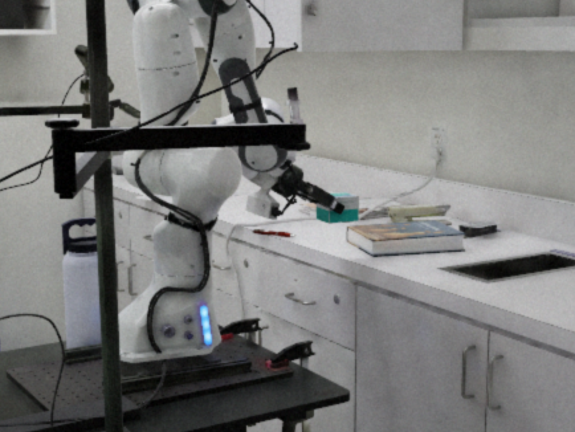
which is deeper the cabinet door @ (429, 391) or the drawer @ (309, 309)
the drawer

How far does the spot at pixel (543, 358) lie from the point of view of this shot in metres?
The depth is 1.82 m.

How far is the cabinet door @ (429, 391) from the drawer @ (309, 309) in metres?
It comes to 0.47 m.

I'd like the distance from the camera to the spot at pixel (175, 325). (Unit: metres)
Depth: 1.85 m.

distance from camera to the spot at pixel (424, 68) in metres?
I'd say 2.98 m.

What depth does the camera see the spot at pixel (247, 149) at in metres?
I'd estimate 2.04 m.

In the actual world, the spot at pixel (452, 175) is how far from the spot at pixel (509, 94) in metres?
Somewhere around 0.33 m.

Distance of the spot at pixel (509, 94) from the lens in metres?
It's 2.68 m away.

